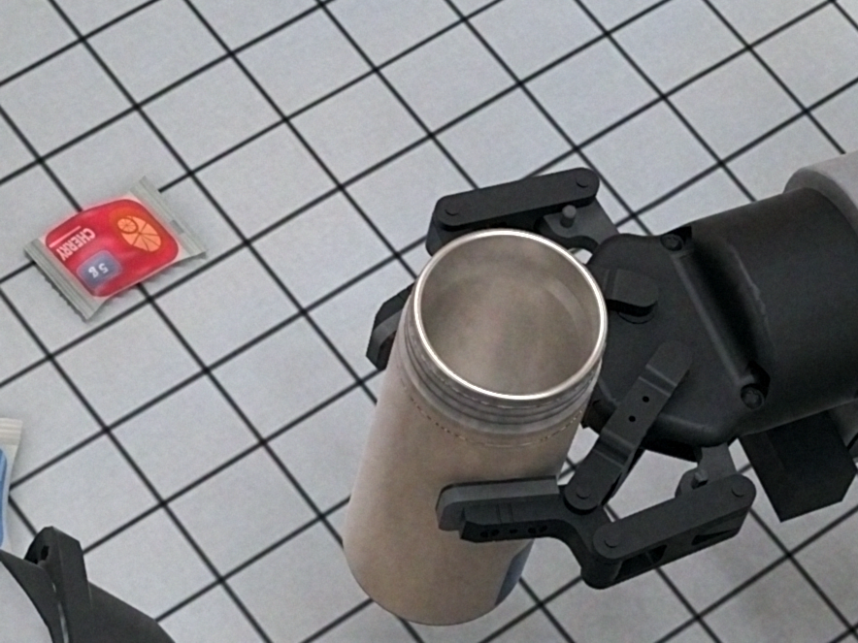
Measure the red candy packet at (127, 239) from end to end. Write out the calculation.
Real span ~ 5.8 cm
Opposite edges: (54, 282), (176, 212)
Apparent span = sqrt((176 - 54)**2 + (282 - 212)**2) = 141 px
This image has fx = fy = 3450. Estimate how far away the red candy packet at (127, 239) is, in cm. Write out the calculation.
Depth = focal length * real span / apparent span = 3450 * 5.8 / 141 = 141.9 cm
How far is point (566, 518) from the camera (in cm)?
111.4
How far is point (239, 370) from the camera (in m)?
1.344
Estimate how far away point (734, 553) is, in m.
1.334
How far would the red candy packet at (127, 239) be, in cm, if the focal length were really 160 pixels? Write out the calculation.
Depth = focal length * real span / apparent span = 160 * 5.8 / 141 = 6.6 cm
